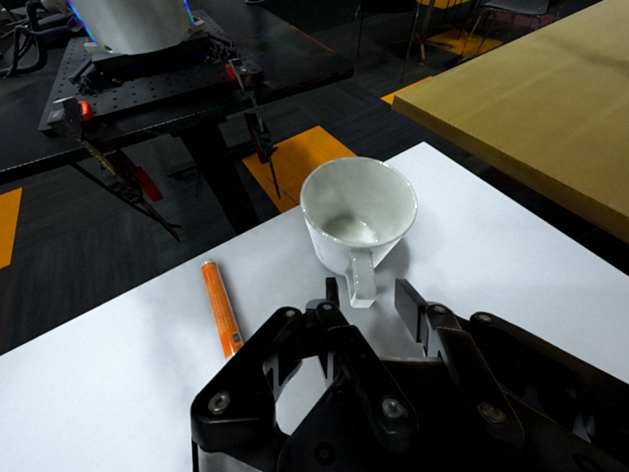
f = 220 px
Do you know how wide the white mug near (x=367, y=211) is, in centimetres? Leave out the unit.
7.9
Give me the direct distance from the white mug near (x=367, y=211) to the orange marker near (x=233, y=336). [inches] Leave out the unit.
7.1
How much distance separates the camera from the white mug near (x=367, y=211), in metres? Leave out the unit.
0.253
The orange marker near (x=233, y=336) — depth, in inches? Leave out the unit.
7.6
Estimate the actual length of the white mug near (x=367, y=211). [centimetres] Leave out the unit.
11.4
